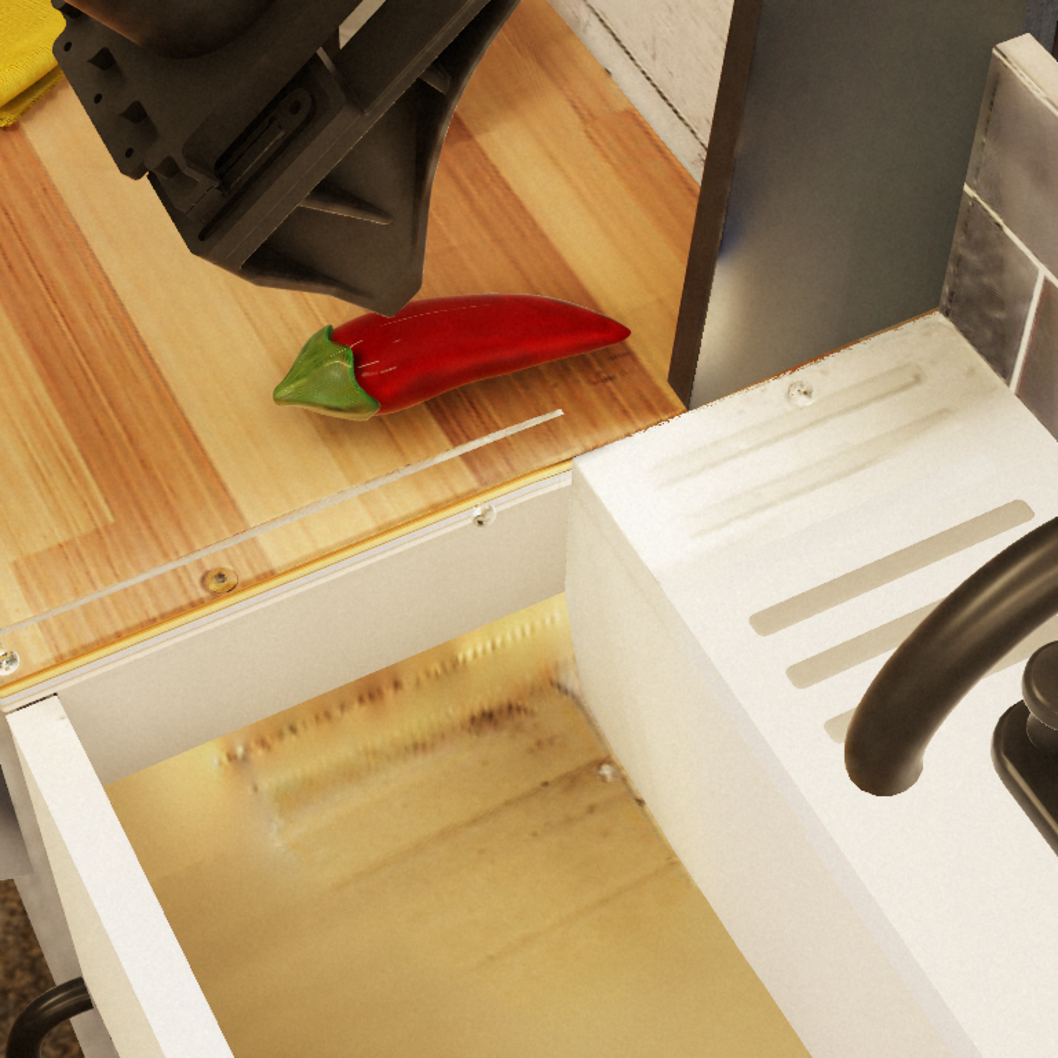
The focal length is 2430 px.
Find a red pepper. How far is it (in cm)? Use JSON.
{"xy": [364, 353], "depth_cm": 64.0}
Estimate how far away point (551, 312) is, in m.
0.659
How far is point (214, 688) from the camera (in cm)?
65.2
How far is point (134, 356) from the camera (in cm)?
67.3
